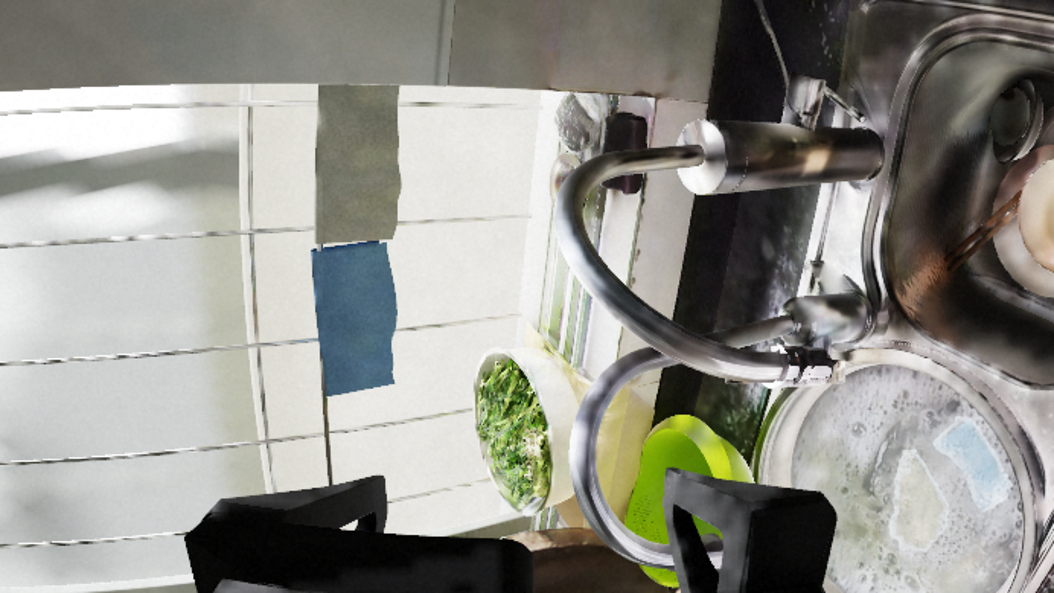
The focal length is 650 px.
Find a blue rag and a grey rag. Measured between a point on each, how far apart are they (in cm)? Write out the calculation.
Blue rag: pixel (349, 273), depth ≈ 64.0 cm
Grey rag: pixel (364, 133), depth ≈ 60.2 cm
Difference across the image ≈ 13.9 cm
Depth difference = 64.0 − 60.2 = 3.8 cm
Straight-line distance = √(difference across the image² + depth difference²) = √(13.9² + 3.8²) = 14.4 cm
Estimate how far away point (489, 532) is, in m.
0.844
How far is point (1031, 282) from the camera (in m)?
0.537
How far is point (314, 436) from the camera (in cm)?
79.8
